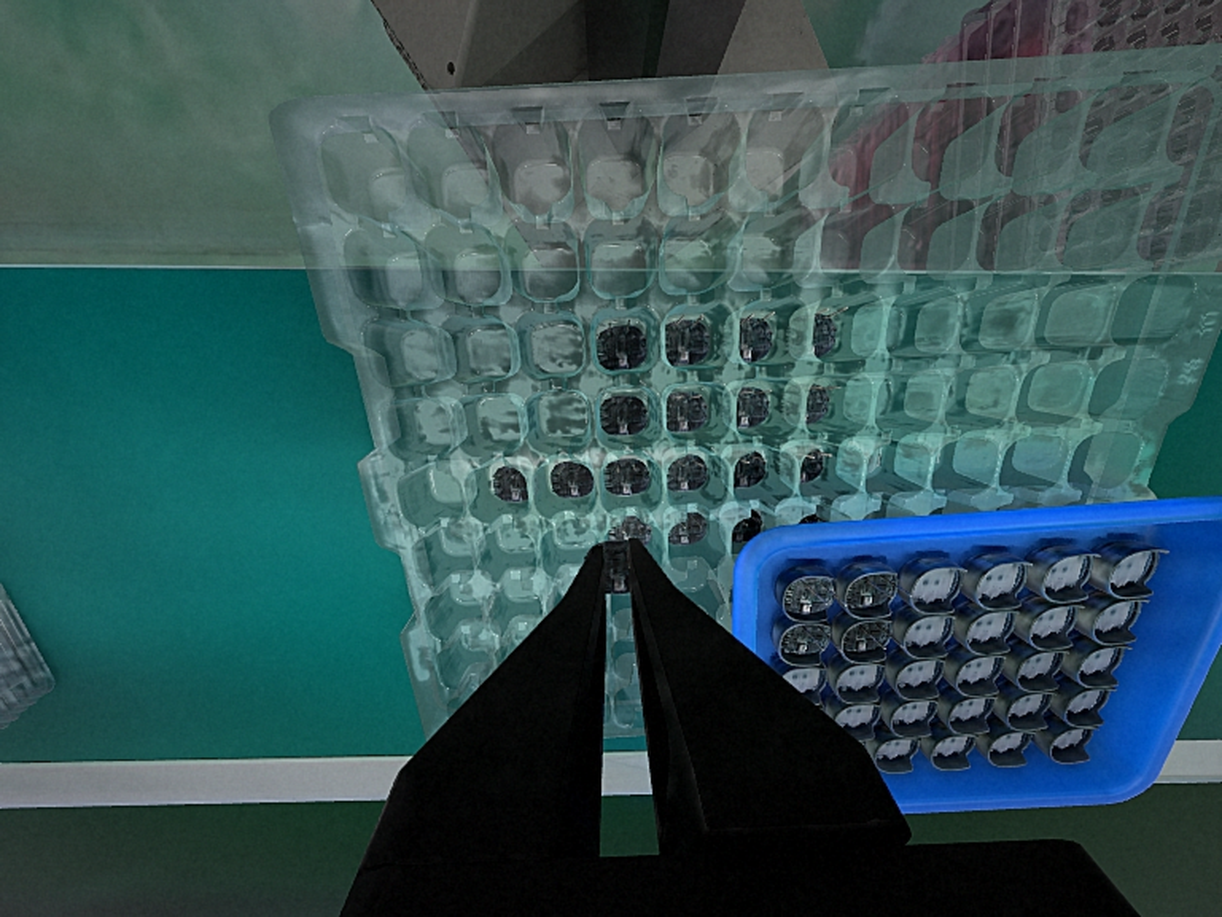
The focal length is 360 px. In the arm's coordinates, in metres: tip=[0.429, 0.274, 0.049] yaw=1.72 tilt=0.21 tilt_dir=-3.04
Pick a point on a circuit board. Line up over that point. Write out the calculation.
Circuit board: at (614, 408)
Where the gripper would land: (611, 479)
Gap right in the image ~ 0.004 m
Gap up in the image ~ 0.038 m
Image right, in the arm's axes = (cos(yaw), sin(yaw)) = (cos(1.72), sin(1.72)) = (-0.149, 0.989)
Image up, in the arm's axes = (-sin(yaw), cos(yaw)) = (-0.989, -0.149)
Move = gap right * image right + gap up * image up = 0.004 * (-0.149, 0.989) + 0.038 * (-0.989, -0.149) = (-0.038, -0.002) m
Goal = tip + move = (0.429, 0.274) + (-0.038, -0.002) = (0.391, 0.272) m
Length of the move = sqrt((-0.038)**2 + (-0.002)**2) = 0.038 m
Lined up before the move (within 0.02 m)? 0.038 >= 0.02, so no
